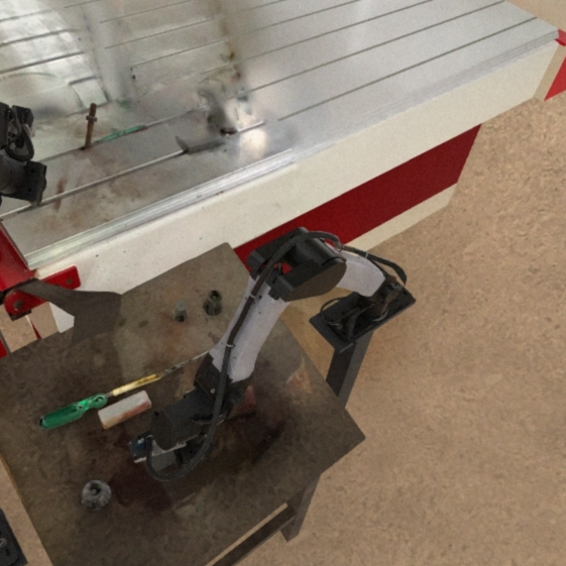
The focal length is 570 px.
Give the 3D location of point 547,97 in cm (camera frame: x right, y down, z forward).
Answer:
(95.6, -67.1, 206.2)

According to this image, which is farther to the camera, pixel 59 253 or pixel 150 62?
pixel 150 62

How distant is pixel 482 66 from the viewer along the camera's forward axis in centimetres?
164.0

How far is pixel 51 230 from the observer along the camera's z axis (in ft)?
3.471

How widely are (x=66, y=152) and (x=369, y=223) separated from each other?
48.15 inches

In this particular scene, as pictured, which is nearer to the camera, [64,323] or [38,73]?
[64,323]

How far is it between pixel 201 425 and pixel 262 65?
3.220 feet

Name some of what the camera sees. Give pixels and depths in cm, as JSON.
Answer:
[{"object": "green handled screwdriver", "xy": [48, 418], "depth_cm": 106.5}, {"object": "whitish rectangular block", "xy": [133, 408], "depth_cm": 110.6}, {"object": "fluted tapered cylinder", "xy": [94, 499], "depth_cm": 99.8}, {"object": "dark grey curved strip", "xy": [105, 312], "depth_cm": 102.3}]

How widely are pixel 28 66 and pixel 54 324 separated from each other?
0.666 metres

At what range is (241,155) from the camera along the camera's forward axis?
1251 mm

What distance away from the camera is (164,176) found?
118.4cm

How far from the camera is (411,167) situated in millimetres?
2067

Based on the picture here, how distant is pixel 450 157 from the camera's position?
87.61 inches

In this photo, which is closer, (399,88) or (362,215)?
(399,88)

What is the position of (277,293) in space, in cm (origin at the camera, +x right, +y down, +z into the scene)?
(-0.7, 1.4, 80.7)

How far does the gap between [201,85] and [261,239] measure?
504 mm

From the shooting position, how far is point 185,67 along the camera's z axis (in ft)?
4.783

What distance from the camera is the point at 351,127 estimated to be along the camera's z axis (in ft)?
4.568
